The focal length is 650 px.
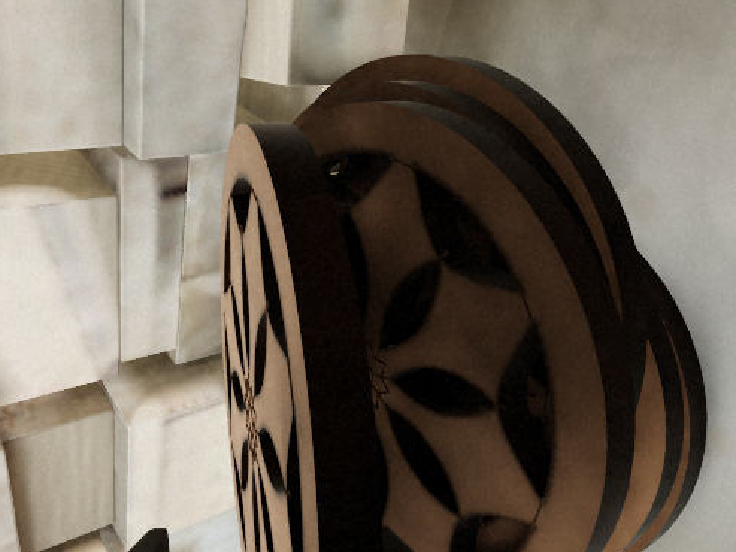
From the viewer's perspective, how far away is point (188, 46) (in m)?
0.186

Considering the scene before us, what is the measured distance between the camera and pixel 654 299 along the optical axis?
0.598ft

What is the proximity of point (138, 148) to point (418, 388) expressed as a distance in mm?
108

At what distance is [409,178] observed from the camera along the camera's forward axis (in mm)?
149

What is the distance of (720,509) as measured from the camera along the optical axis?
0.186 metres

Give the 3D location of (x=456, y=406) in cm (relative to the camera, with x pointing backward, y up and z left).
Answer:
(-15.7, -3.2, -2.0)

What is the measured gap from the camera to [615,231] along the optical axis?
0.459 feet

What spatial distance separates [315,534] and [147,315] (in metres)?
0.172

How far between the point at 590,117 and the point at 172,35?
11.9cm

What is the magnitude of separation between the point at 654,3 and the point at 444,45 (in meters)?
0.071

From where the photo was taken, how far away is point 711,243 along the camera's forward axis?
178 mm

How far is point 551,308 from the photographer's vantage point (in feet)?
0.414

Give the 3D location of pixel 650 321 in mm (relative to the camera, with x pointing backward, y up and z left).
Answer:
(-177, -13, -71)

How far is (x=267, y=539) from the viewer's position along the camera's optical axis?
14.0 centimetres
